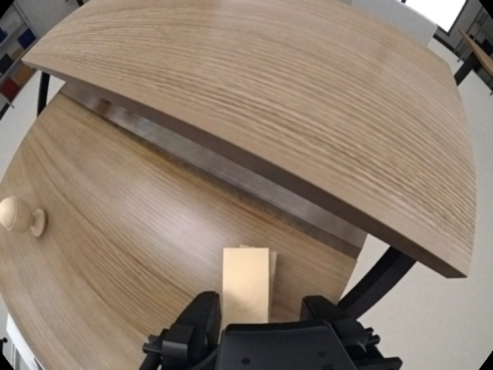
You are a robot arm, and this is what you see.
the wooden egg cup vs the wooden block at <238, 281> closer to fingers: the wooden block
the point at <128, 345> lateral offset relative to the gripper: left by 13.4 cm
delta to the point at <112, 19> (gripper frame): left by 14.7 cm; up by 24.1 cm; forward by 2.6 cm
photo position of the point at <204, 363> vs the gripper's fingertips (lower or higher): lower
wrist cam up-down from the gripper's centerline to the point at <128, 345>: down by 10.2 cm
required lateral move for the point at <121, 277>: left
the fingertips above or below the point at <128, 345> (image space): above
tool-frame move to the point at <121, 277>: left by 14.1 cm; down by 2.7 cm; forward by 6.7 cm
